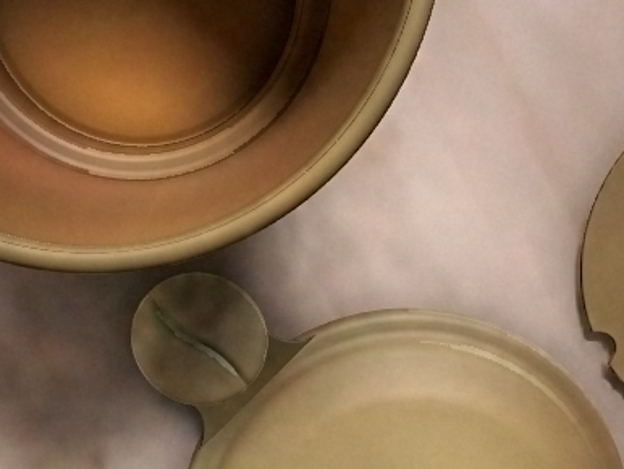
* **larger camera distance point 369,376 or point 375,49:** Point 369,376
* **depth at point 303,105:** 136 mm
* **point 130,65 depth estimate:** 155 mm
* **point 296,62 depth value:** 149 mm
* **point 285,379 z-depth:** 159 mm
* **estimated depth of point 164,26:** 155 mm
